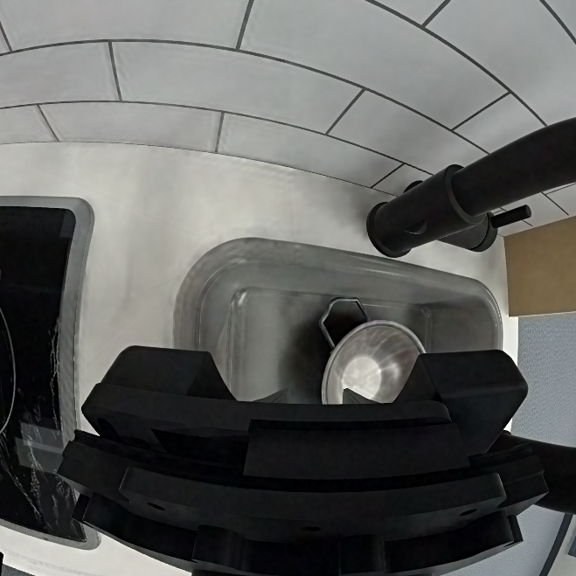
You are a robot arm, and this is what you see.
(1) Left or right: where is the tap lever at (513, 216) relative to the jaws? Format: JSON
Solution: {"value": "right"}
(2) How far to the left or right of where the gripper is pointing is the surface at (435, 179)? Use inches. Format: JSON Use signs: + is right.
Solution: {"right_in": 2.2}
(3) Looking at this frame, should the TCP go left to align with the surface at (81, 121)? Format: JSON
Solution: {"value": true}
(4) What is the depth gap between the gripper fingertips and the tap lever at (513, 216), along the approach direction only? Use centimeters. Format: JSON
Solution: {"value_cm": 3.5}
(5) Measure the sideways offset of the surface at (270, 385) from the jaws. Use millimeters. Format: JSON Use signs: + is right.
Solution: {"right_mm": -34}
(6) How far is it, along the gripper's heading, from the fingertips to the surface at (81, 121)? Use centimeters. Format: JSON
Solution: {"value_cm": 2.4}
